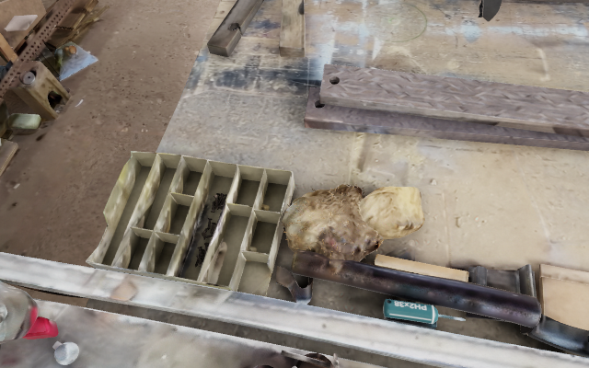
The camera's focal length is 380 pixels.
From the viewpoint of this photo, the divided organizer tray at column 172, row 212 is 52.7 centimetres away.
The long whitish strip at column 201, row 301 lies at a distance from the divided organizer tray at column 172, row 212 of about 14.1 centimetres.
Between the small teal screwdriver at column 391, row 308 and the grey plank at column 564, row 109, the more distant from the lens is the grey plank.
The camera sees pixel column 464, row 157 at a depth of 55.1 centimetres.
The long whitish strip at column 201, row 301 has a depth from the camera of 44.5 centimetres.
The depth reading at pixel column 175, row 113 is 63.5 centimetres.
